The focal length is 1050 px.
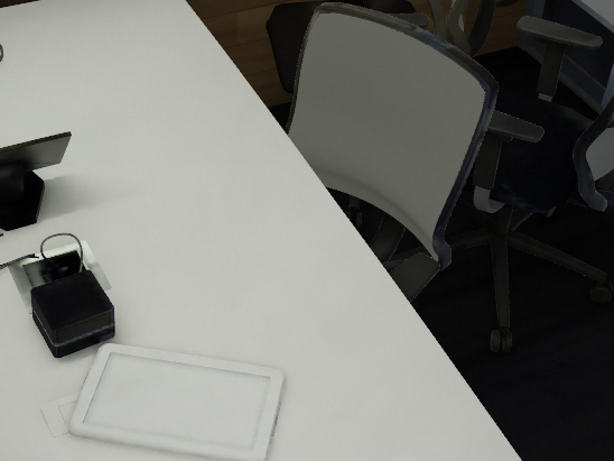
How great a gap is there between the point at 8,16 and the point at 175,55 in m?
0.464

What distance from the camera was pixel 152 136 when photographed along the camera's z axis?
2.339m

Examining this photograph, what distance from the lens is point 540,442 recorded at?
269.5 centimetres

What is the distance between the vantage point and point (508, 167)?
273.3cm

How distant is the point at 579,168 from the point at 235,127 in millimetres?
845

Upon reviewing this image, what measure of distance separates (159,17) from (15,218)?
0.846m

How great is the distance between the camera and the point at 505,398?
9.174 feet

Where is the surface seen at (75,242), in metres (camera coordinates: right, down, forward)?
(-0.456, 0.024, 2.068)

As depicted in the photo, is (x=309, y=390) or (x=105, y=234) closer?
(x=309, y=390)

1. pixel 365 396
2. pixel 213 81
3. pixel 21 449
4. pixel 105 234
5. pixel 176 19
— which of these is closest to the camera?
pixel 21 449

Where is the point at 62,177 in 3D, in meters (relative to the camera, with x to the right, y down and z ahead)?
(-0.518, -0.111, 2.216)

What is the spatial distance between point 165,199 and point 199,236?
13.6cm

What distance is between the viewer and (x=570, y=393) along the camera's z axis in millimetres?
2822

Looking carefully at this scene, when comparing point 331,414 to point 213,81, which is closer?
point 331,414

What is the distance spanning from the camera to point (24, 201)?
6.961 ft

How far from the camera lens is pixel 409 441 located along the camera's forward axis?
69.07 inches

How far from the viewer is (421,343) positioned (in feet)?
6.294
